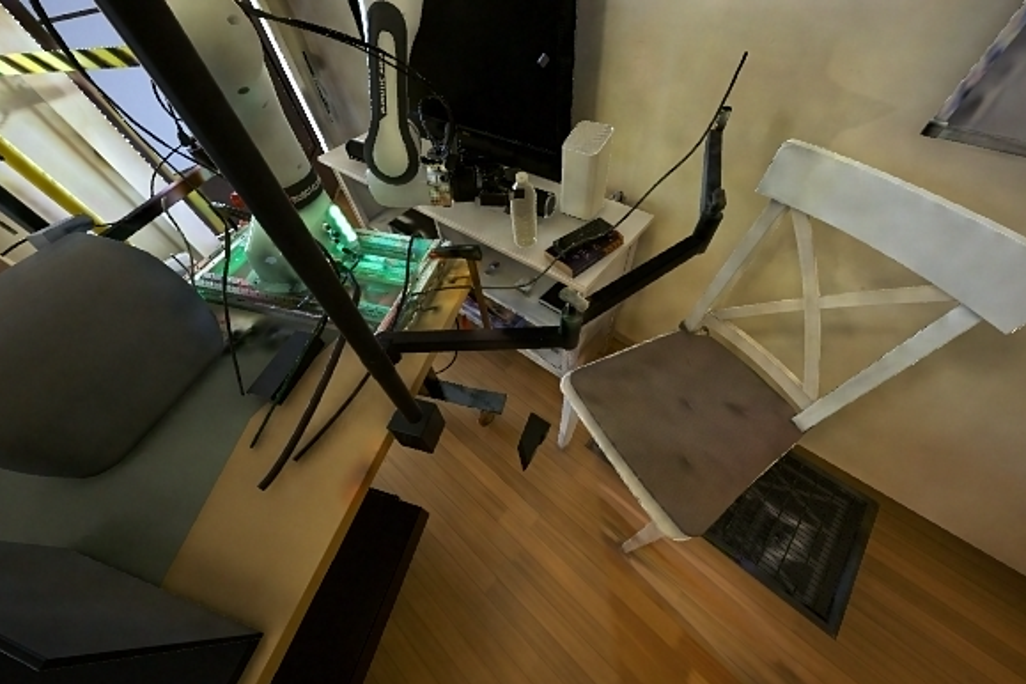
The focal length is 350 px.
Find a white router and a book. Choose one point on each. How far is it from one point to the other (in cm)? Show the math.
White router: pixel (578, 176), depth ≈ 91.4 cm
Book: pixel (596, 256), depth ≈ 89.2 cm
Gap in the image plane ≈ 21.9 cm
Depth gap = 91.4 − 89.2 = 2.2 cm
Total distance = √(gap in the image plane² + depth gap²) = √(21.9² + 2.2²) = 22.0 cm
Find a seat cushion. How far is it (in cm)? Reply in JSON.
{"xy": [697, 427], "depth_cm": 79.1}
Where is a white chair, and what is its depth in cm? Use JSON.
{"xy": [1010, 296], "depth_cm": 47.7}
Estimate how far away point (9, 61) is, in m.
1.03
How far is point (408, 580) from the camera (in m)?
1.07
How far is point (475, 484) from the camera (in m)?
1.22
